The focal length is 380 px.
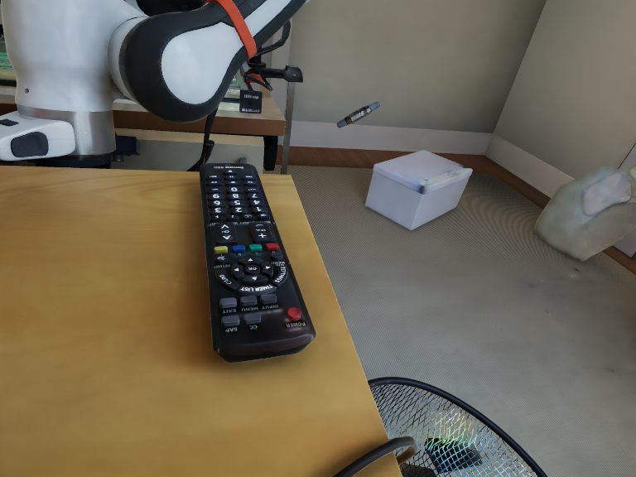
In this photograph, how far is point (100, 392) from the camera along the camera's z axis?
17.1 centimetres

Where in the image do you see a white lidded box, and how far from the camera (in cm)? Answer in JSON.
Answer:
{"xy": [413, 174], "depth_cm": 183.0}

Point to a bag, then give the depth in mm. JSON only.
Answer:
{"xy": [600, 221], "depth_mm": 1705}

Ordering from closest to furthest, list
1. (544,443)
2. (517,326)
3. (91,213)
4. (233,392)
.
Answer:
1. (233,392)
2. (91,213)
3. (544,443)
4. (517,326)

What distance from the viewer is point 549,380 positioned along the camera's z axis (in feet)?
3.902

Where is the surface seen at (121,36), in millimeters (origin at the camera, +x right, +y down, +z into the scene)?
(-195, -201, 373)

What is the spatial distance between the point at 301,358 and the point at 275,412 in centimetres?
3.4

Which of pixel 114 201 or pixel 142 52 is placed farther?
pixel 142 52

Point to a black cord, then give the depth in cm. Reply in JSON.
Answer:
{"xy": [385, 450], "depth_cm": 15.6}

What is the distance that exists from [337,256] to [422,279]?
363mm

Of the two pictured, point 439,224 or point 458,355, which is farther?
point 439,224

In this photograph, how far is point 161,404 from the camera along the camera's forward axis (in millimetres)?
170

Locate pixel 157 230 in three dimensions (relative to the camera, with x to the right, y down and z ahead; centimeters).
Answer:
(-12.0, -0.6, 28.0)

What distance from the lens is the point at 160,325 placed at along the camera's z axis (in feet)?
0.681

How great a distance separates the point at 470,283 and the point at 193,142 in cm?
132.7

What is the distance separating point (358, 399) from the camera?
0.611 feet

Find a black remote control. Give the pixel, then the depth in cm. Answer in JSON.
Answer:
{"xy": [238, 222], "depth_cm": 26.1}

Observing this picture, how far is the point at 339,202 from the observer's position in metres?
2.000

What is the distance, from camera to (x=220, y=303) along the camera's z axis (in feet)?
0.622

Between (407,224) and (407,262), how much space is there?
11.49 inches

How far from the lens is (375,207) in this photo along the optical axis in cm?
195.6

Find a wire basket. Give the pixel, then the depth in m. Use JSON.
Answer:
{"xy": [452, 399], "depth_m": 0.577}
